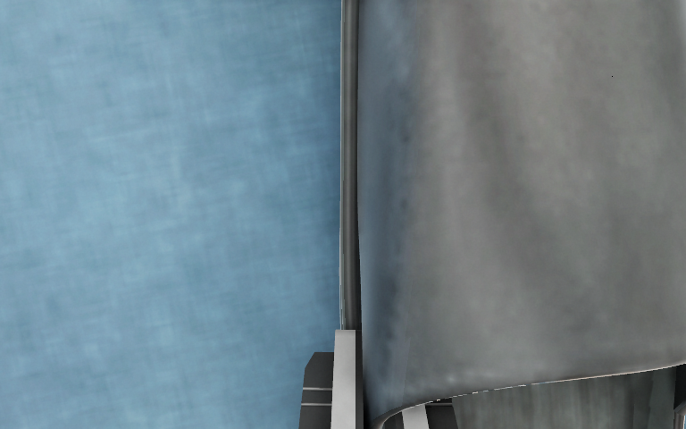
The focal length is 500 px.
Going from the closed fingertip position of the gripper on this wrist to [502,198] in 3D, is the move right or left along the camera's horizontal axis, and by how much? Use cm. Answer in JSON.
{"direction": "right", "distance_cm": 2.3}

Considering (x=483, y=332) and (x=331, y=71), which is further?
(x=331, y=71)

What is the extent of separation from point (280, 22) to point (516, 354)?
12.0cm

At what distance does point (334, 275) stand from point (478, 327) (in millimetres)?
77

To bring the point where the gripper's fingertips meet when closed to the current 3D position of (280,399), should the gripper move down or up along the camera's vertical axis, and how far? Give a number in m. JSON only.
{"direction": "down", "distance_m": 0.022}

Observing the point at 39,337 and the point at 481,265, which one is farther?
the point at 39,337

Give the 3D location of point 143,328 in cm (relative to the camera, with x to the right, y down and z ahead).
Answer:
(-6.5, 3.7, 16.3)

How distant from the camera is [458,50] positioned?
0.327 feet

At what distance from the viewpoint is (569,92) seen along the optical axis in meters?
0.10

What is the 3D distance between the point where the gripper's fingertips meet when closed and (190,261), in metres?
0.07

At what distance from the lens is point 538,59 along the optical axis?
0.10 meters

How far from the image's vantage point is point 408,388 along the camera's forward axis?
10.0 centimetres

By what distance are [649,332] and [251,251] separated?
11.2 centimetres

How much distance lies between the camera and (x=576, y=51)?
103mm

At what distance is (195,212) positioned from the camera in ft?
0.53

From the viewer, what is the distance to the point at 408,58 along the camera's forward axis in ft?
0.34

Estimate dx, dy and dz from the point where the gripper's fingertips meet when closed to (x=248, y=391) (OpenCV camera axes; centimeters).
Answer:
(-3.9, 1.8, 4.1)

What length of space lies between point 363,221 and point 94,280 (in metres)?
0.10

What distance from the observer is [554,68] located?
101 mm

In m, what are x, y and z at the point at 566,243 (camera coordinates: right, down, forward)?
(0.042, 0.005, 0.094)

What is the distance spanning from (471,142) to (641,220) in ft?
0.12

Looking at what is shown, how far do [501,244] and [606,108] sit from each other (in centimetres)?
3.7

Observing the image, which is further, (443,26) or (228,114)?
(228,114)

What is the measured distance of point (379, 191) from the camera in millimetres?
110

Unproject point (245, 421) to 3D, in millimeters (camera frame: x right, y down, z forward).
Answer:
(-33, 69, 168)
